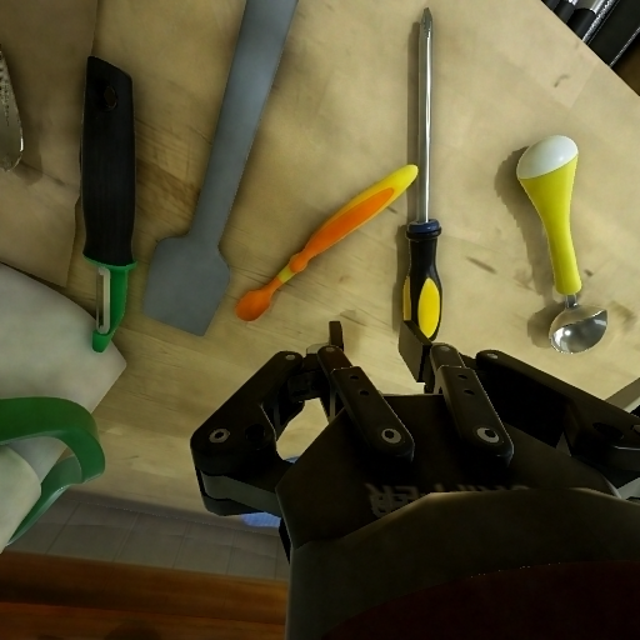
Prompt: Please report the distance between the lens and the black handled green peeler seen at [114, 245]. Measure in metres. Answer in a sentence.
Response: In camera coordinates, the black handled green peeler seen at [114, 245] has a depth of 0.175 metres.

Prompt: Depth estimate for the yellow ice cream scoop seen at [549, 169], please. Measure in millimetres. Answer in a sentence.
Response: The z-distance from the camera to the yellow ice cream scoop seen at [549, 169] is 150 millimetres.

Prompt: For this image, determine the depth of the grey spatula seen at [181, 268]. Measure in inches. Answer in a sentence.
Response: Seen from the camera, the grey spatula seen at [181, 268] lies at a depth of 7.8 inches.

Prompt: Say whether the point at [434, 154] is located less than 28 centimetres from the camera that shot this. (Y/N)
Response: Y

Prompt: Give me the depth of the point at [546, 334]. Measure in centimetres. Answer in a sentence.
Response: In this image, the depth of the point at [546, 334] is roughly 24.5 centimetres.

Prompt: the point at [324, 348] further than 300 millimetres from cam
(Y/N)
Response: N

